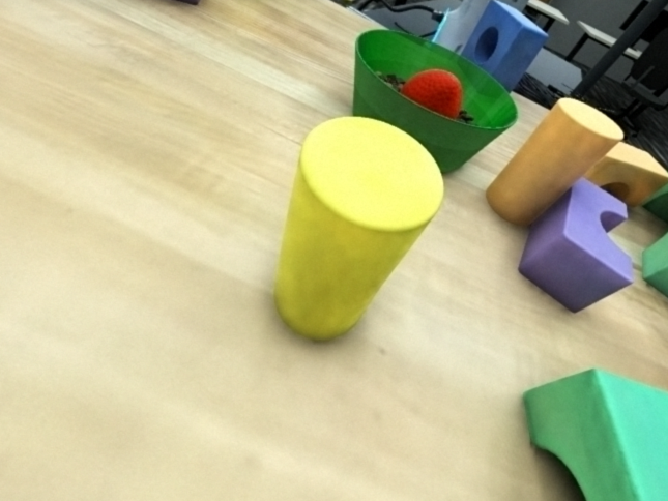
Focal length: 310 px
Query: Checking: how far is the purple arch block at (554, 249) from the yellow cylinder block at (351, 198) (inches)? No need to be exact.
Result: 5 in.
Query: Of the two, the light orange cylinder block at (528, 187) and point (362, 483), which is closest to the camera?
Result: Point (362, 483).
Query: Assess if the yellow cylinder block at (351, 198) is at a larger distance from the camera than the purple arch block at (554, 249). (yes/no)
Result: No.
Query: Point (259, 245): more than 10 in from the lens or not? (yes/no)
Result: No.
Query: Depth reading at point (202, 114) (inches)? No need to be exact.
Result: 7 in.
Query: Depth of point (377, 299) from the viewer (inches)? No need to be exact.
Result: 6 in.
